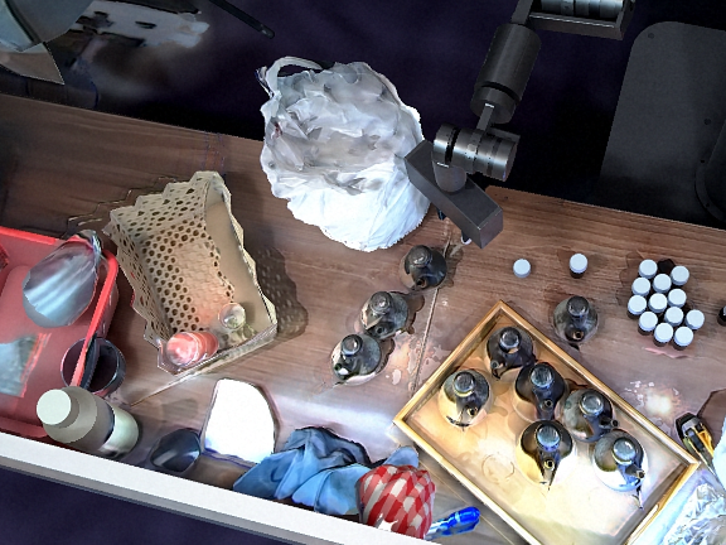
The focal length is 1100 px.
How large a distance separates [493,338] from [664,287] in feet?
0.879

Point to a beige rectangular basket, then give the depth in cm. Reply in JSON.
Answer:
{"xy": [206, 244], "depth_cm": 181.5}

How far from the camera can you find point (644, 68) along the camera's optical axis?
2.154 meters

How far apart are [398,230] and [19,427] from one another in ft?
2.173

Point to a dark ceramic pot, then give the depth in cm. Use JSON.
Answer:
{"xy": [455, 396], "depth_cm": 162.8}

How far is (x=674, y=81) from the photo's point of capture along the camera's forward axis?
7.010 feet

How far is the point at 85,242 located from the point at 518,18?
74.8 centimetres

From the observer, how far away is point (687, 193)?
2.063m

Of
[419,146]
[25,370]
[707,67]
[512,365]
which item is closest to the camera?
[419,146]

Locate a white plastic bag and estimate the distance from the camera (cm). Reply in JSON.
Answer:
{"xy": [361, 150], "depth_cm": 170.3}

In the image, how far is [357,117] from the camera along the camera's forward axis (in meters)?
1.675

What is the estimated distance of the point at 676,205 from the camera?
81.09 inches

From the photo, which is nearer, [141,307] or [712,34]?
[141,307]

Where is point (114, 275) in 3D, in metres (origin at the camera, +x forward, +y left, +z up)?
(1.717, 0.387, -0.005)

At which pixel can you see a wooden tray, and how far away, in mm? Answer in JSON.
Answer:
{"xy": [509, 498], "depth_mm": 1615}

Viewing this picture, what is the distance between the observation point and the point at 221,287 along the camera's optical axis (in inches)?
70.36

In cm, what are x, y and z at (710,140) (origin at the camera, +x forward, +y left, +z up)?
(208.9, -66.6, 25.3)

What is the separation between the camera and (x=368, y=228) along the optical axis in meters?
1.661

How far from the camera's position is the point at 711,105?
2.111 metres

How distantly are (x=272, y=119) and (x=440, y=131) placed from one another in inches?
17.10

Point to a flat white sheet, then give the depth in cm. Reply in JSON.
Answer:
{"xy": [235, 409], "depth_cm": 171.2}

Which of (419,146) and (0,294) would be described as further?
(0,294)
